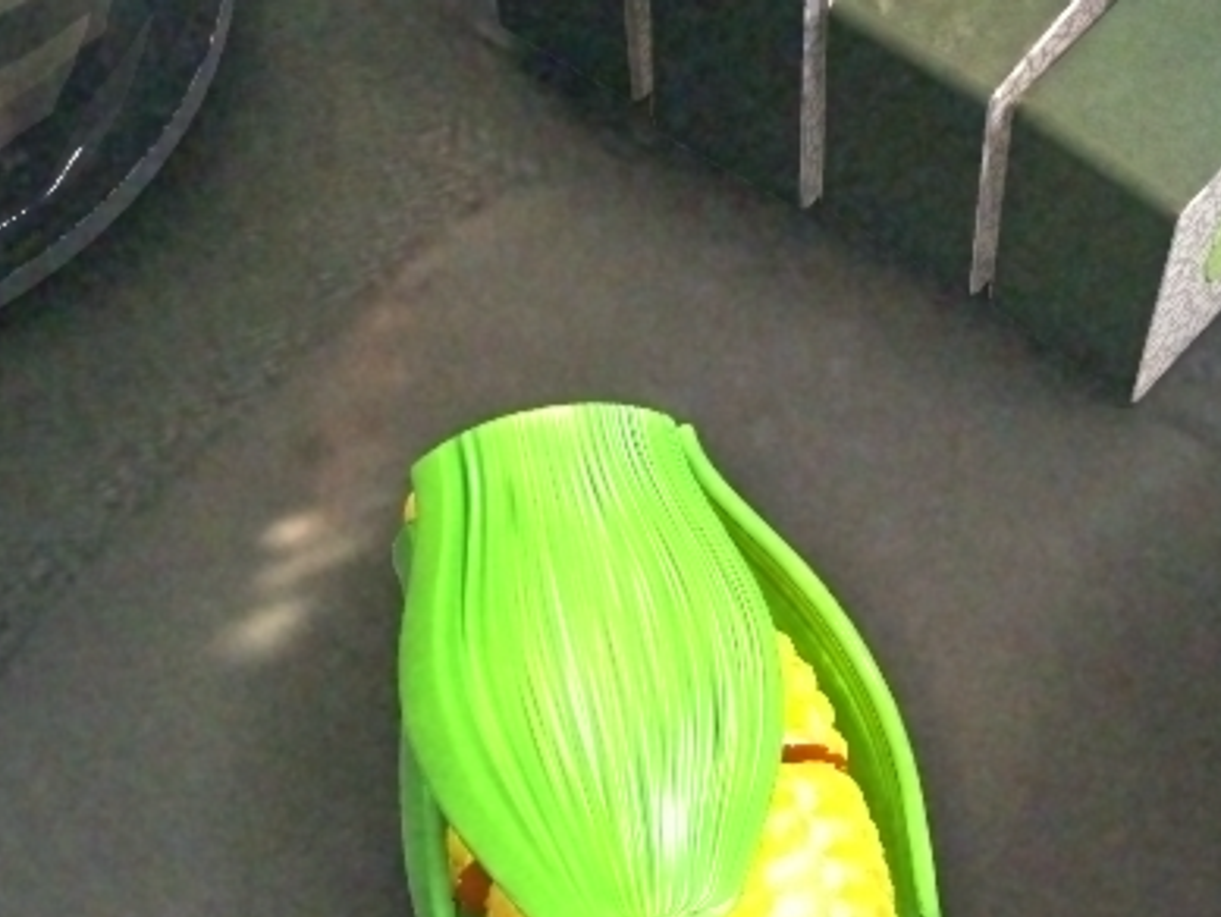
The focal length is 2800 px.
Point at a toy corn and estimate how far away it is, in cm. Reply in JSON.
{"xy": [575, 588], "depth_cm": 24.5}
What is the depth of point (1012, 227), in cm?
29.7
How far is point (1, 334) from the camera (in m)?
0.31
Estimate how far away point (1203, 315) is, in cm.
30.8
